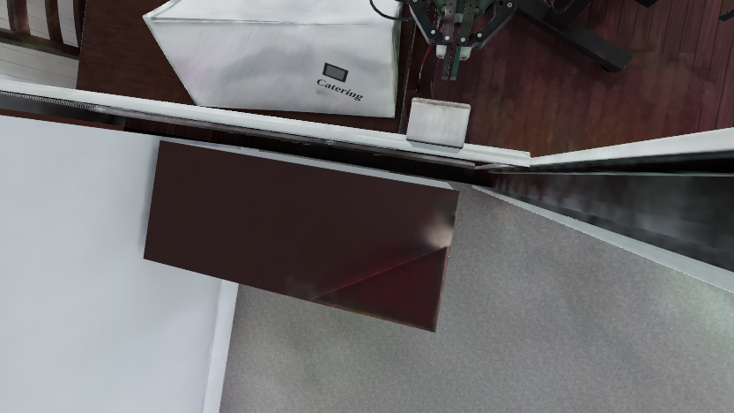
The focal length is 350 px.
Operator: What is the width of the low cabinet?
Robot: 17 in
Operator: What is the length of the low cabinet at its widest or tallest, whichever is longer?
Robot: 36 in
Operator: Could you estimate how far the white folded bag is from the camera?
Robot: 31 in
Operator: So how far away from us is the low cabinet in this picture?
Robot: 39 in
